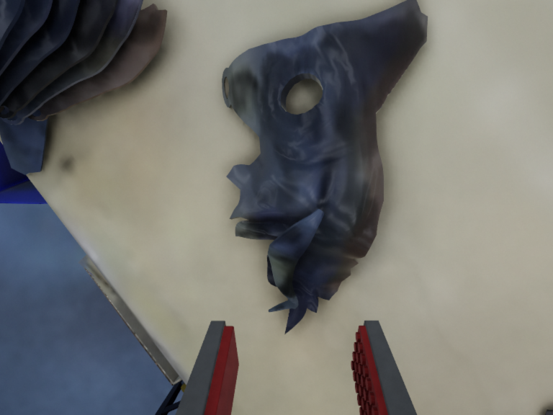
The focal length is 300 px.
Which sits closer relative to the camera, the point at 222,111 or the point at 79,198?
the point at 222,111

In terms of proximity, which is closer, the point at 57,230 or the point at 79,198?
the point at 79,198

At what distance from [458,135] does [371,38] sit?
65mm

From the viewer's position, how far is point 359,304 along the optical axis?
18.2 cm

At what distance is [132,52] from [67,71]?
0.038 metres

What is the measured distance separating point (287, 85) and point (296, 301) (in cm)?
12.1

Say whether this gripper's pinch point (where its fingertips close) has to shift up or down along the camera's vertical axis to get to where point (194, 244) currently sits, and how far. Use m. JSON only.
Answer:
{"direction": "up", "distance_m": 0.023}

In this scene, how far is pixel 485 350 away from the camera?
0.165 meters

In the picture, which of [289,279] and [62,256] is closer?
[289,279]

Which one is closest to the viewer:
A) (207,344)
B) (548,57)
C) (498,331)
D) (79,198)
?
(207,344)

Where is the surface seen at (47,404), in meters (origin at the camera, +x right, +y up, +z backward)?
(-1.087, -0.937, -1.493)

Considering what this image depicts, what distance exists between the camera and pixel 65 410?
1464 mm

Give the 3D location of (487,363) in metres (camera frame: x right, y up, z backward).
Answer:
(0.121, -0.089, -0.166)

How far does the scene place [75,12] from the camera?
15.7 centimetres

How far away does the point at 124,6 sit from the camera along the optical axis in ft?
0.520

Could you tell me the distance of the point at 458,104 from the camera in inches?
5.82

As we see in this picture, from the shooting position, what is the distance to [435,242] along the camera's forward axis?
16.3 cm

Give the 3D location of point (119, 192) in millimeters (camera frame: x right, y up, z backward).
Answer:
(-110, 10, -218)

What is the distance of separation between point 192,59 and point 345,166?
11.5cm

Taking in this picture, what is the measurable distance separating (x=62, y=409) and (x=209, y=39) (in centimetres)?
191.9

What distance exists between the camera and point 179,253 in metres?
0.213

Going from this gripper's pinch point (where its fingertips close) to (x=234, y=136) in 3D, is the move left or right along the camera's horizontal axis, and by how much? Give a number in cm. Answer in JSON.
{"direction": "left", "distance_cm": 3.2}

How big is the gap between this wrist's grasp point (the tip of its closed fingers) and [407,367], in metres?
0.117

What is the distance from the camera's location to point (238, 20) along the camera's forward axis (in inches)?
6.78

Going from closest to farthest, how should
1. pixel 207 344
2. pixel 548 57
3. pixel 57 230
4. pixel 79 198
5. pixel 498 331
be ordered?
pixel 207 344
pixel 548 57
pixel 498 331
pixel 79 198
pixel 57 230

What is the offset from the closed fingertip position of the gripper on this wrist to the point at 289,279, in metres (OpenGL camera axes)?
(0.001, 0.009, -0.061)

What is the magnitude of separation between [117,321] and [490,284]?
1.407 meters
